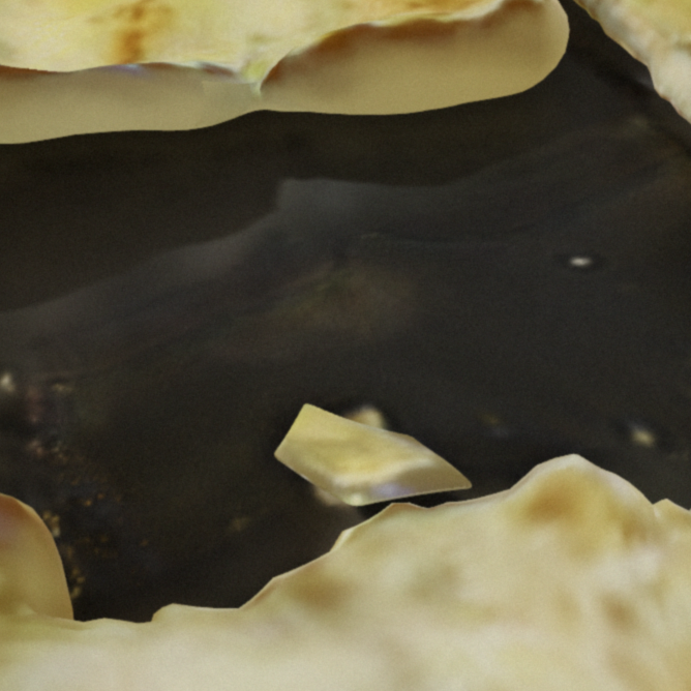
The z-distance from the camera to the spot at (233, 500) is 19.3cm.
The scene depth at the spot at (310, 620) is 15.3cm.
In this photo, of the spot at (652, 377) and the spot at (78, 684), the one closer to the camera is the spot at (78, 684).
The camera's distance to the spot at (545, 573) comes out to 15.3cm.
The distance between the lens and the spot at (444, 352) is 21.2cm.
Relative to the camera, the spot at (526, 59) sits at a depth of 24.1cm.
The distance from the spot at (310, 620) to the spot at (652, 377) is 8.6cm.
